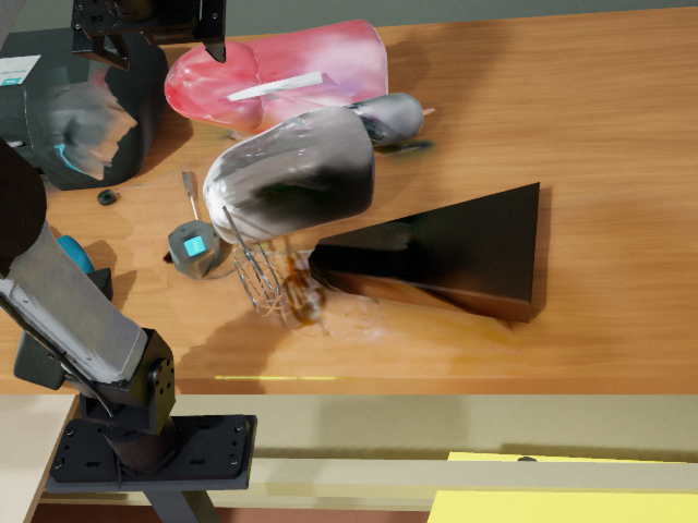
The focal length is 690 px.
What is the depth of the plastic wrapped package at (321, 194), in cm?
89.0
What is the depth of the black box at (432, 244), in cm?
84.4
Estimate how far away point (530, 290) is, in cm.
78.4
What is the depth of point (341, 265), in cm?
84.2
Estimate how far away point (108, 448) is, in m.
0.72
